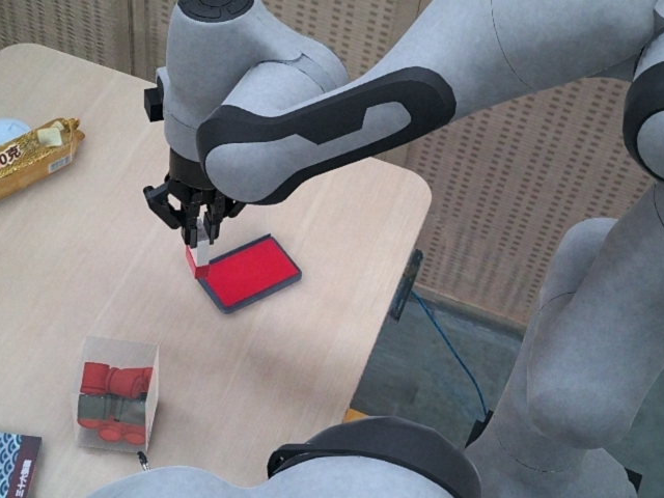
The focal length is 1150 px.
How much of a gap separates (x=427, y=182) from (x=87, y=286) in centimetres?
86.6

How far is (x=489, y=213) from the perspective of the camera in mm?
2180

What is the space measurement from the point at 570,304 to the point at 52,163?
32.56 inches

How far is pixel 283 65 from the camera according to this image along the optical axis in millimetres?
1045

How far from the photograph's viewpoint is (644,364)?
1.024 metres

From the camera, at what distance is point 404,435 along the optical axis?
606mm

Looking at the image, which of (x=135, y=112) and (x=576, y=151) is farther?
(x=576, y=151)

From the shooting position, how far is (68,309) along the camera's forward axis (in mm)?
1467

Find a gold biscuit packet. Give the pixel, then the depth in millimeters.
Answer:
[49,142], 1572 millimeters

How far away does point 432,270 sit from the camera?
7.732ft

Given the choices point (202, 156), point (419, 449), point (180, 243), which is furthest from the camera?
point (180, 243)

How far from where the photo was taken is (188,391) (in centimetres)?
141.1

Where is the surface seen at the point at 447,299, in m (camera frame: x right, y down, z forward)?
(0.242, 0.105, 2.393)

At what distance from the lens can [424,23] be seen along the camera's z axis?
922 mm

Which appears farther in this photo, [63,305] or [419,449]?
[63,305]

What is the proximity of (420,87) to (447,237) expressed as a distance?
1375 millimetres

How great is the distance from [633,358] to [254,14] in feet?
1.512

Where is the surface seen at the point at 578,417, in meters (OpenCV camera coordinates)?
(0.221, 0.151, 1.027)
